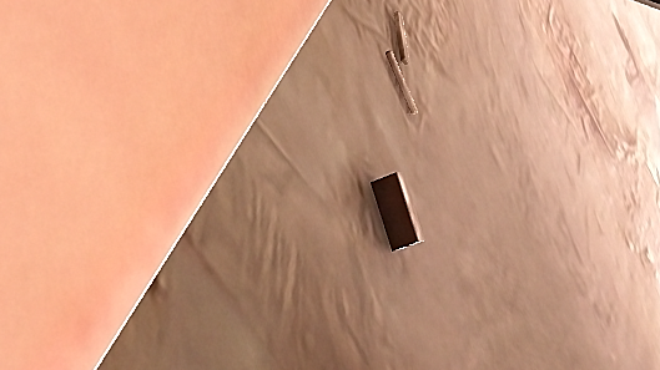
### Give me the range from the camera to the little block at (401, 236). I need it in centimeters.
68.5 centimeters

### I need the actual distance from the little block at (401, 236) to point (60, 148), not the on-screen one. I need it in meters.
0.480 meters

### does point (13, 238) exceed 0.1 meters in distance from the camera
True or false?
True

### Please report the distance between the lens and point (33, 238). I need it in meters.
0.198 meters

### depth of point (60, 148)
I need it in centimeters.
21.1 centimeters

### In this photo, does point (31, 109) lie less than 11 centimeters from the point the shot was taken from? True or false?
False

